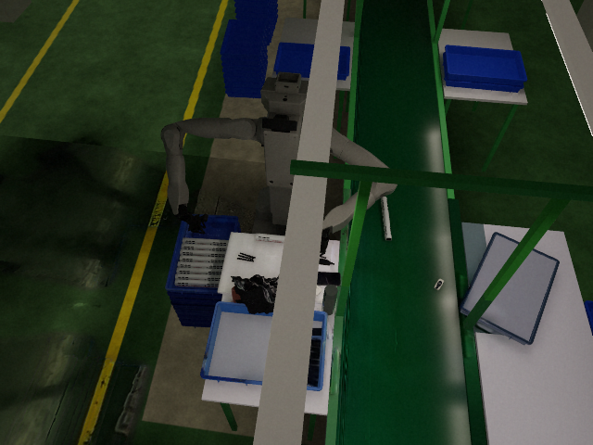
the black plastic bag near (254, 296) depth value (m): 2.25
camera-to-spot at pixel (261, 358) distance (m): 2.24
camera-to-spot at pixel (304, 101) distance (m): 2.44
